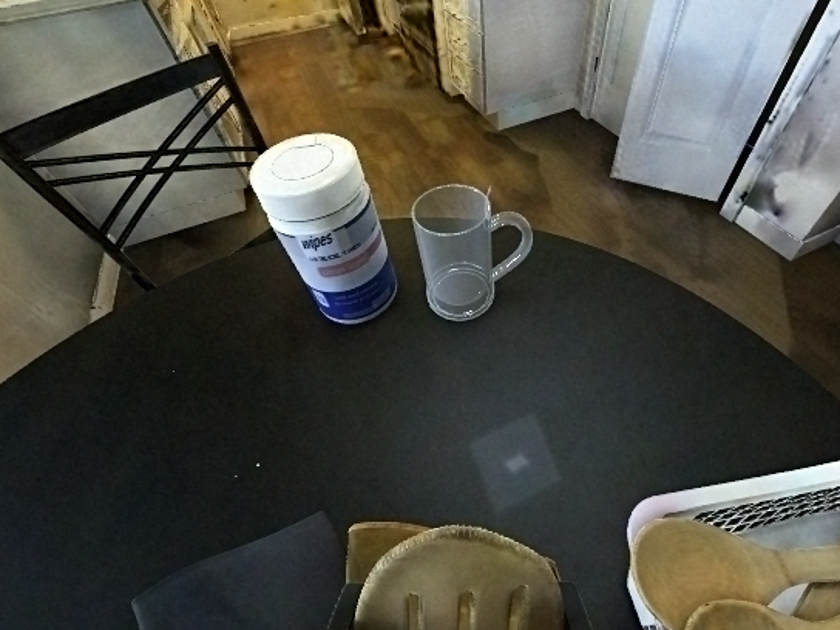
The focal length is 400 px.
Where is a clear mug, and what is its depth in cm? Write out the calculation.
Position in the image: (459, 215)
Edge pixels: (464, 185), (487, 307)
Size in pixels = sqrt((487 - 464)^2 + (307 - 185)^2) = 124 px
True size: about 15.7 cm
Distance from the camera = focal length * true size / size in pixels = 400 * 15.7 / 124 = 50.6 cm
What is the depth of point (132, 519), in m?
0.39
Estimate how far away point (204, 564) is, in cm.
16.4
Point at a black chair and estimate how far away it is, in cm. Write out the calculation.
Position in the image: (215, 62)
Edge pixels: (60, 212), (214, 41)
Size in pixels = sqrt((214 - 60)^2 + (212 - 41)^2) = 230 px
True size: about 46.7 cm
Distance from the camera = focal length * true size / size in pixels = 400 * 46.7 / 230 = 81.2 cm
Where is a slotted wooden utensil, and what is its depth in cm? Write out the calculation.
Position in the image: (453, 564)
Edge pixels: (364, 582), (557, 582)
Size in pixels = 557 - 364 = 193 px
True size: about 5.1 cm
Distance from the camera = focal length * true size / size in pixels = 400 * 5.1 / 193 = 10.6 cm
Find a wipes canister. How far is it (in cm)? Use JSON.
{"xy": [331, 243], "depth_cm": 41.5}
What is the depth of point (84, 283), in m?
1.49
